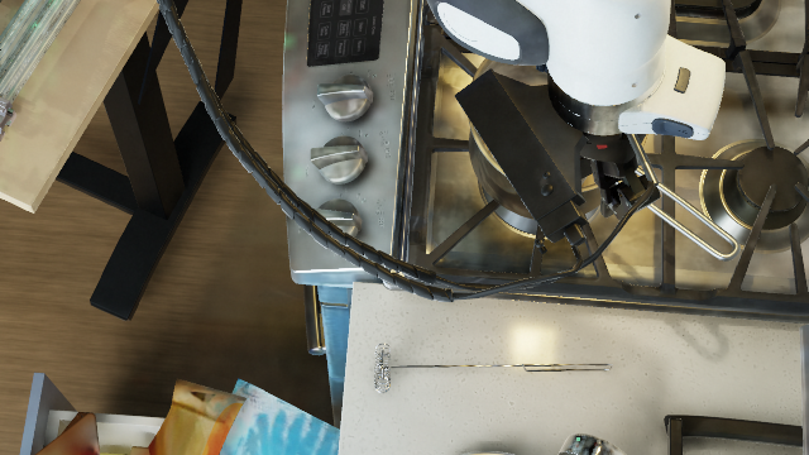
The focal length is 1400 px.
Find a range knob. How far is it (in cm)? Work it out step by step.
Position in the image: (329, 161)
Edges: (318, 170), (365, 149)
Apparent size = √((365 - 318)² + (170 - 149)²) = 51 px
True size ≈ 5.3 cm
Distance = focal length · true size / apparent size = 1400 · 5.3 / 51 = 145.5 cm
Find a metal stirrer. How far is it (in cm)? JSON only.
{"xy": [381, 365], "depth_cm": 133.9}
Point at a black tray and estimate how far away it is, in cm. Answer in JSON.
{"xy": [700, 424], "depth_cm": 133.8}
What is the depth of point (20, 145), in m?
1.467
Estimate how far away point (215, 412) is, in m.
1.883
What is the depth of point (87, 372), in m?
2.288
